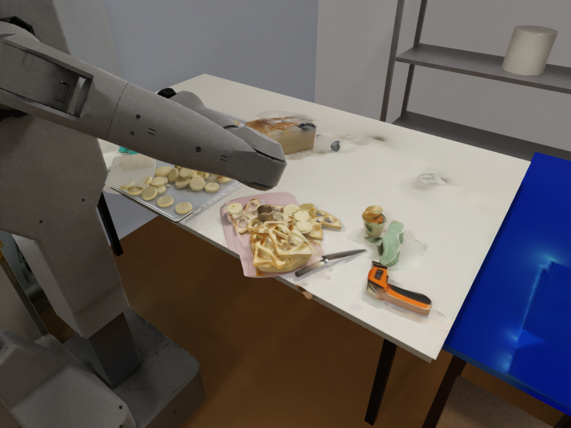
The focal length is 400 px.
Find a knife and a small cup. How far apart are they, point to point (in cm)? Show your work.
Knife: pixel (297, 273), depth ~ 106.2 cm
Small cup: pixel (369, 217), depth ~ 118.1 cm
Gap in the image plane ~ 26.2 cm
Depth gap = 118.1 - 106.2 = 11.9 cm
Total distance = sqrt(gap in the image plane**2 + depth gap**2) = sqrt(26.2**2 + 11.9**2) = 28.8 cm
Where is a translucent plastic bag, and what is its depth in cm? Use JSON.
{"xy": [121, 165], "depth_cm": 143.9}
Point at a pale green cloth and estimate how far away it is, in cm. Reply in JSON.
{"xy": [395, 231], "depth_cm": 114.4}
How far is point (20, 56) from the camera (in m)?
0.623
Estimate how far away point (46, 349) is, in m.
1.178
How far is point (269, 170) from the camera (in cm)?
81.6
